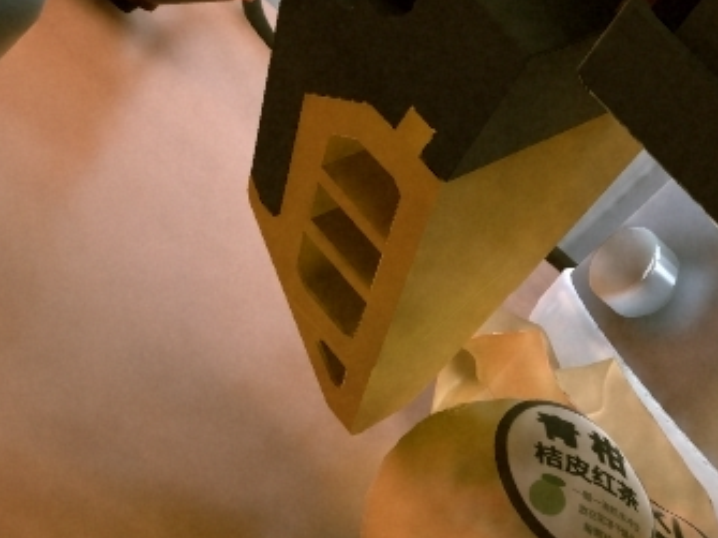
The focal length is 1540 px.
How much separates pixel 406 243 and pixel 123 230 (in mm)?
74

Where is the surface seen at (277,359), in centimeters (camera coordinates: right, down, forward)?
(-1.2, 1.4, 23.4)

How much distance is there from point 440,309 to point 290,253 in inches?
0.75

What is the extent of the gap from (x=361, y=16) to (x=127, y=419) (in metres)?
0.056

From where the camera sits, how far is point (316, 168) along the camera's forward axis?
16.7 centimetres

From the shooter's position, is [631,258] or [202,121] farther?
[631,258]

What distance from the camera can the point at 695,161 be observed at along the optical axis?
12.5 centimetres

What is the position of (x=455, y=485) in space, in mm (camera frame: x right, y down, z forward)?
(11, 25, 179)

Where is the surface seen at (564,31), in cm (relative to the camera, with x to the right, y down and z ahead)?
(1.9, -2.2, 14.3)

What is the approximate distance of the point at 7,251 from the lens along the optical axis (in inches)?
7.26

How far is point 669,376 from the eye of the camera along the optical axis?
0.359 meters

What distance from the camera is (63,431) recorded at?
0.161 m

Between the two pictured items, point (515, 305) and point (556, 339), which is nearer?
point (556, 339)

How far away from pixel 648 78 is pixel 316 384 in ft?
0.402

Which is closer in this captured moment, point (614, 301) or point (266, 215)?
point (266, 215)

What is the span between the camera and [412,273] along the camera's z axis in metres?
0.164

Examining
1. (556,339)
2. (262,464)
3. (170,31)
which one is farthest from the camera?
(556,339)

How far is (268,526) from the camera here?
18.4 cm

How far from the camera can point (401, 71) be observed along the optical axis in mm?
147

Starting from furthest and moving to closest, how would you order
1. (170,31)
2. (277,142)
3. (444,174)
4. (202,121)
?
1. (170,31)
2. (202,121)
3. (277,142)
4. (444,174)

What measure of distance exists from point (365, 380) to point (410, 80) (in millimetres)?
50

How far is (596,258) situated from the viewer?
0.372 metres
